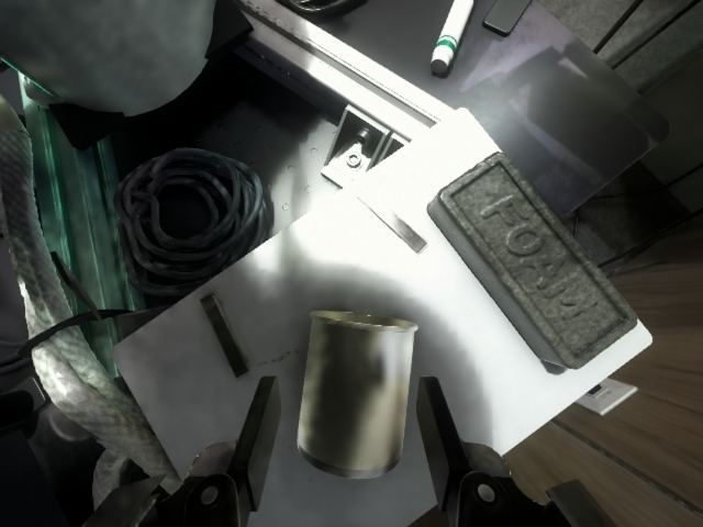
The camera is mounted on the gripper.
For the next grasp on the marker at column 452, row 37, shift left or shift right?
Looks like right.
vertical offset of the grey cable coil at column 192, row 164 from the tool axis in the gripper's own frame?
Shift 3.0 inches up.
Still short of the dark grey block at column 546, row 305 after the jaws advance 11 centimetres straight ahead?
Nope.
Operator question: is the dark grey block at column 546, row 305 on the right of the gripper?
Yep.
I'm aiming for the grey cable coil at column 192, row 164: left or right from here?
It's left for the grey cable coil at column 192, row 164.
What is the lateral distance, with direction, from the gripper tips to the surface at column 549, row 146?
It comes to 7.0 inches to the right.
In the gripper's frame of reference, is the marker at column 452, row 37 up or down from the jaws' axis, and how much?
Shift 7.1 inches up.
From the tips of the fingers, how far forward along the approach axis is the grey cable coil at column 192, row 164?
6.8 inches forward.
